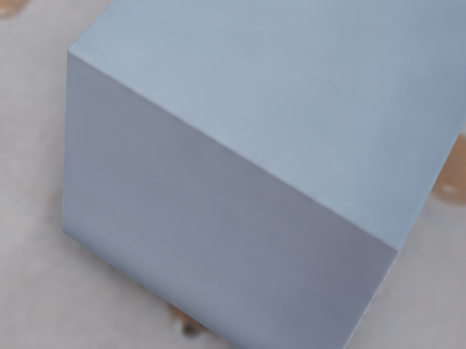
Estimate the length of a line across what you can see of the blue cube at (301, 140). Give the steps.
True size ≈ 6.8 cm
Edge pixels: (85, 29), (423, 203)
Size in pixels = √((423 - 85)² + (203 - 29)²) = 380 px
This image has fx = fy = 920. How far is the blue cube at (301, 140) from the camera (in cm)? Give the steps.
Depth = focal length × true size / size in pixels = 920 × 6.8 / 380 = 16.5 cm
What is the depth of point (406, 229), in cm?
15.5
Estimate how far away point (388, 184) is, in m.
0.16
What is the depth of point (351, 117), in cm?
16.8
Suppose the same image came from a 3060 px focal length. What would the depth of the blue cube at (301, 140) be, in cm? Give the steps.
Depth = focal length × true size / size in pixels = 3060 × 6.8 / 380 = 54.8 cm
